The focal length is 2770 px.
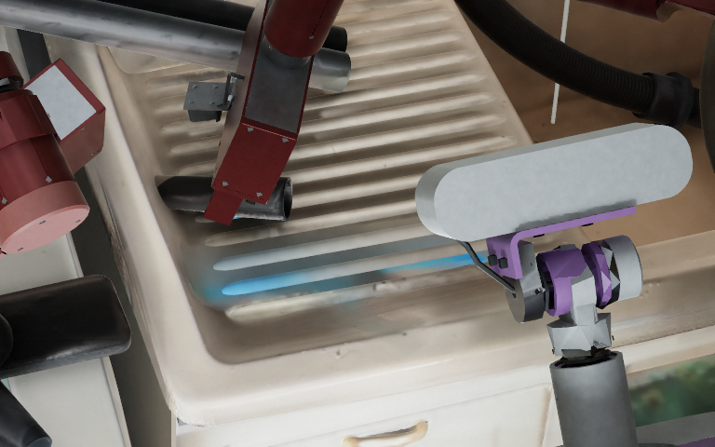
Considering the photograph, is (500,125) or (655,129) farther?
(500,125)

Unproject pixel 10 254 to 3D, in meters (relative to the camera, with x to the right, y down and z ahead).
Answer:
(-0.257, 0.023, 2.049)

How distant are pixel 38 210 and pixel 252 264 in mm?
668

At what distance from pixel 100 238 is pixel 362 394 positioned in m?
0.402

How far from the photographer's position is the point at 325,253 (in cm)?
217.5

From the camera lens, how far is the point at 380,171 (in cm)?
223.7

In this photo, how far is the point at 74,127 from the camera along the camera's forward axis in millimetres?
1690

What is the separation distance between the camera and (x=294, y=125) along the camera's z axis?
6.578ft

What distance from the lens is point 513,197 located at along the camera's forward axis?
61.57 inches

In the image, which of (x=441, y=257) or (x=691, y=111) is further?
(x=691, y=111)

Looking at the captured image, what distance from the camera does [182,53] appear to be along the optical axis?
221.6 cm

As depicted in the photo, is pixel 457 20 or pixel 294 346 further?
pixel 457 20

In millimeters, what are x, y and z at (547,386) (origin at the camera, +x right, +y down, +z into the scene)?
(159, 137, 2315)

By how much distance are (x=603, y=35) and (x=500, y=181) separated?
105.1 cm

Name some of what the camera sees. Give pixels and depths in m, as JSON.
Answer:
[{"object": "black hose", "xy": [664, 93], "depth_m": 2.587}]

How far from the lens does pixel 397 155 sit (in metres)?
2.245

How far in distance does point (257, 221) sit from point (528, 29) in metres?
0.413

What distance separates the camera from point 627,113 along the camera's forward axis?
8.718ft
